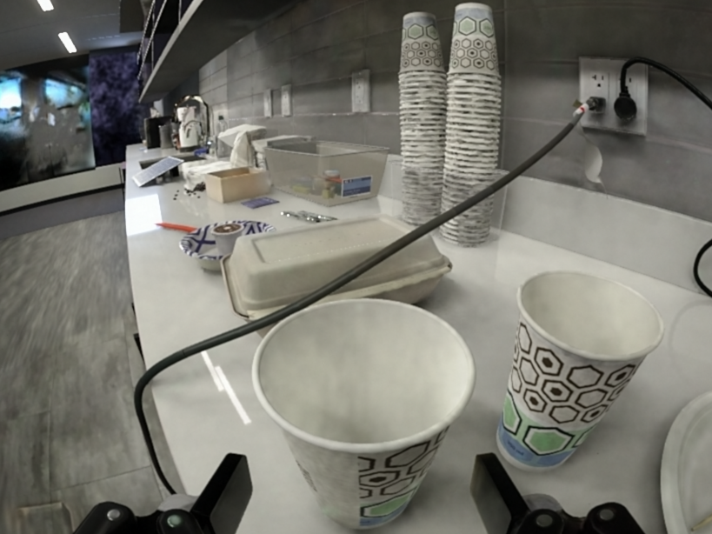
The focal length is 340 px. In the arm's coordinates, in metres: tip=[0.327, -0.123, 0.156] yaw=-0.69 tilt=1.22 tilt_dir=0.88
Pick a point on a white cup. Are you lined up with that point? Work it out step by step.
White cup: pixel (369, 429)
Where the gripper would land if it went straight down: (359, 518)
Error right in the picture ≈ 0.007 m
Error up in the picture ≈ 0.055 m
Picture right, in the arm's axes = (cos(yaw), sin(yaw)) = (cos(-0.69), sin(-0.69)) = (0.771, -0.637)
Picture up, in the arm's axes = (-sin(yaw), cos(yaw)) = (0.637, 0.771)
Move = error right × picture right + error up × picture up = 0.007 × (0.771, -0.637) + 0.055 × (0.637, 0.771) = (0.040, 0.038) m
New position = tip + move = (0.327, -0.123) + (0.040, 0.038) = (0.367, -0.085) m
Distance to move = √(0.040² + 0.038²) = 0.055 m
Lined up (within 0.02 m)? 0.055 ≥ 0.02, so no
